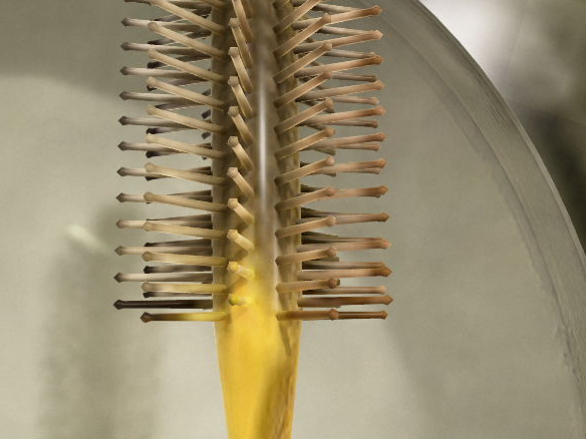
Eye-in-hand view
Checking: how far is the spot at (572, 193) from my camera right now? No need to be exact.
Estimated at 15 cm.

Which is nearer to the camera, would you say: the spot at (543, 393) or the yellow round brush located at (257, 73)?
Pretty sure it's the yellow round brush located at (257, 73).

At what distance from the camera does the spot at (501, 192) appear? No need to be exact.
Approximately 17 cm.

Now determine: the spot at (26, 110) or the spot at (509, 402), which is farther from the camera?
I think the spot at (26, 110).

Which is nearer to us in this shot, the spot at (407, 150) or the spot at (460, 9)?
The spot at (460, 9), it seems.

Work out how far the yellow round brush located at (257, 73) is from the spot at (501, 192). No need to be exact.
roughly 9 cm

